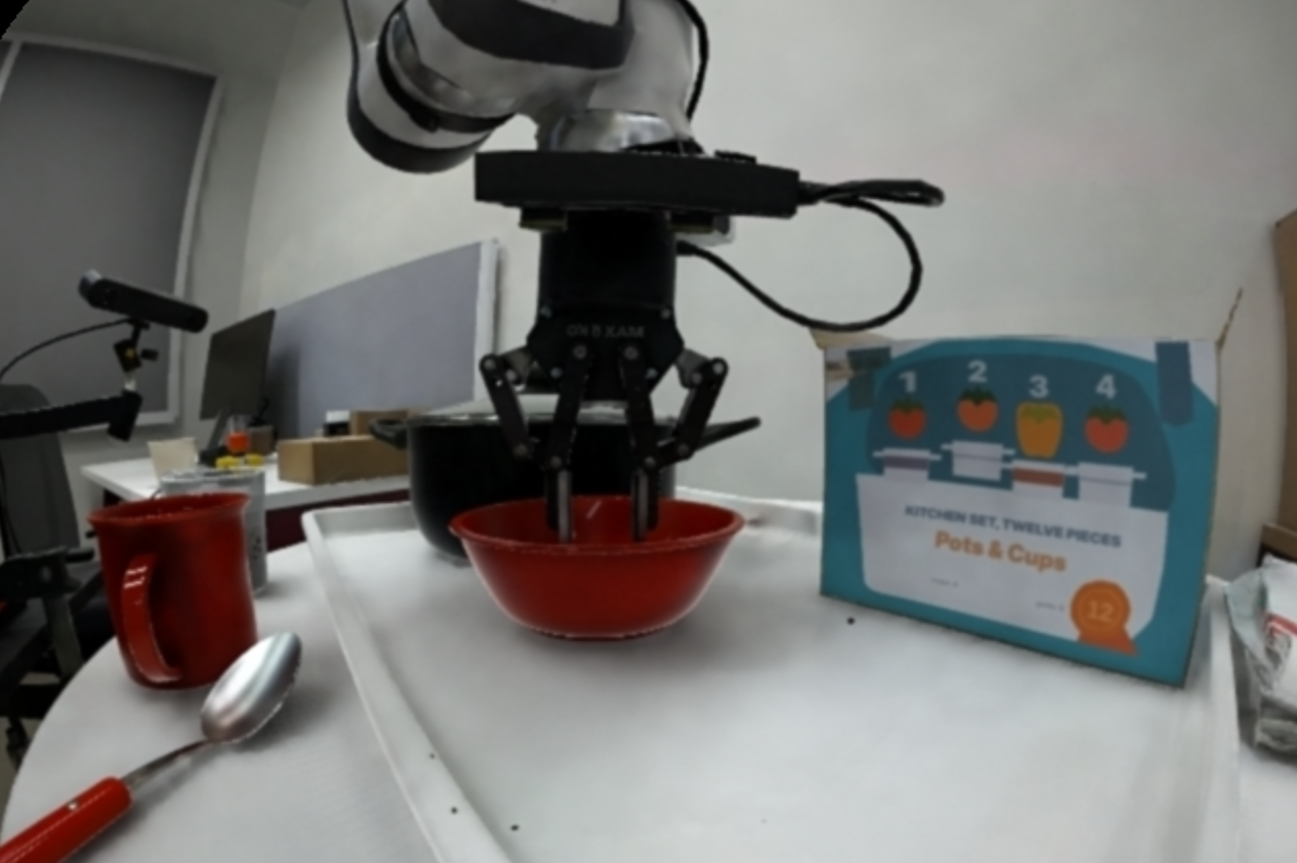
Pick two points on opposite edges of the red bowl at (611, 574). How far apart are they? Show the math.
True span ~ 12.1 cm
Edge pixels: (475, 568), (718, 568)
Span in pixels = 718 - 475 = 243 px
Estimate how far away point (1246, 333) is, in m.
0.64
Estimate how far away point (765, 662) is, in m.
0.26
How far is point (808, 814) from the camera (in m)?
0.15
